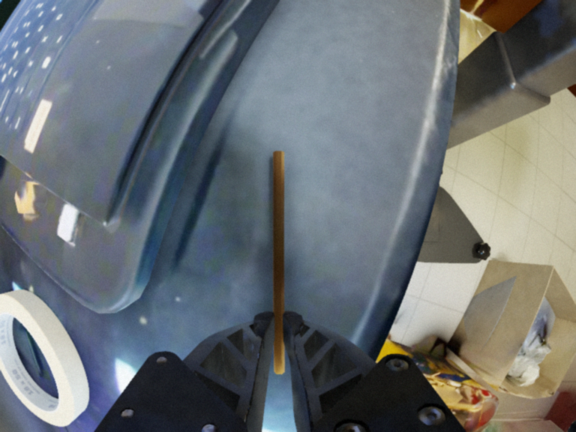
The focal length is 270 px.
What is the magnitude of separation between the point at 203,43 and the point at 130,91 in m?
0.045

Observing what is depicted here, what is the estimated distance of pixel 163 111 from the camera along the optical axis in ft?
0.374

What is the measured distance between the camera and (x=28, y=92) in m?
0.100

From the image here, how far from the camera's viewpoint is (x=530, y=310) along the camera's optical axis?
1.865 ft

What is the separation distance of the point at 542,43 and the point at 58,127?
1.679ft

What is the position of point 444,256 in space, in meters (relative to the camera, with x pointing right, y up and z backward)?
(0.553, -0.145, -0.848)

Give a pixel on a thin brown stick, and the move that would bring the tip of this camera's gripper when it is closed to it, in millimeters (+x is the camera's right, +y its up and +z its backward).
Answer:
[278, 160], offset (0, 72, 3)

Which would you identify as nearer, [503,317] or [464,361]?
[503,317]

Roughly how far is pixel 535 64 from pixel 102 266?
1.684ft

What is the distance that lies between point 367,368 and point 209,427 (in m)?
0.042

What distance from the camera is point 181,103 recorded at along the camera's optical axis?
0.114m

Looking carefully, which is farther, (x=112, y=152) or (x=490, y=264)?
(x=490, y=264)

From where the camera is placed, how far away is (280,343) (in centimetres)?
10.9

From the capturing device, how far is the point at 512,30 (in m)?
0.249

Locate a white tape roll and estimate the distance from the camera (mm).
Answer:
(63, 370), 104 mm

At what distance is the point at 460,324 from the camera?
878 mm

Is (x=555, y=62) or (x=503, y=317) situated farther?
(x=503, y=317)

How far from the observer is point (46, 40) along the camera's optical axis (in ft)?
0.331

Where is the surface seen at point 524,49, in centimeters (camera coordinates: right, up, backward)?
(34.8, 24.6, -23.7)
